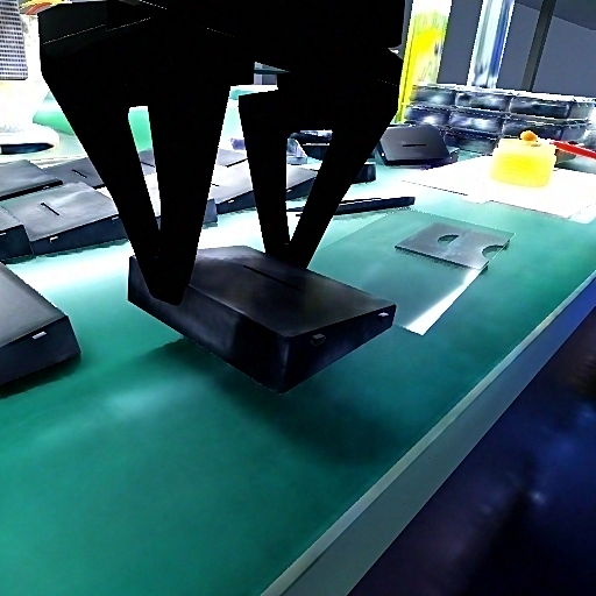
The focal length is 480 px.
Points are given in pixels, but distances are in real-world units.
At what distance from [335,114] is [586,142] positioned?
705 mm

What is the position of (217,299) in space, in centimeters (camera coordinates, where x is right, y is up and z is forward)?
(-2.4, -0.1, 13.9)

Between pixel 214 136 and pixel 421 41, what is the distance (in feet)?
2.475

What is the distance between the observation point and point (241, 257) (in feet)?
0.612

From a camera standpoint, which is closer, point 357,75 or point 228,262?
point 357,75

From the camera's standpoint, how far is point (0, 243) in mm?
233

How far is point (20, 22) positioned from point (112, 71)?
1.272ft

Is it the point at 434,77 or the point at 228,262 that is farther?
the point at 434,77

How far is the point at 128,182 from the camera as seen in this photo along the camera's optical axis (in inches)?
5.80

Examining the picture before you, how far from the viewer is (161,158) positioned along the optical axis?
0.123 m

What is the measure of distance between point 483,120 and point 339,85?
0.545 m

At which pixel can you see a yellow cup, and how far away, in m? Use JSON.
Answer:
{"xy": [511, 167], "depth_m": 0.471}

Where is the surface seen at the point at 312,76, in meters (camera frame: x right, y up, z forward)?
(0.005, 0.074, 0.160)

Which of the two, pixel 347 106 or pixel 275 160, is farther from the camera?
pixel 275 160

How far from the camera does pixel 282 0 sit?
121 millimetres

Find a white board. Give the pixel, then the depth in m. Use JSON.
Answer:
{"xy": [574, 196], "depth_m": 0.457}

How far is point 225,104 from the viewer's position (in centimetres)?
12.0

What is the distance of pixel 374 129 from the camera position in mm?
169

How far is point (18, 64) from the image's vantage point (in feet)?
1.401
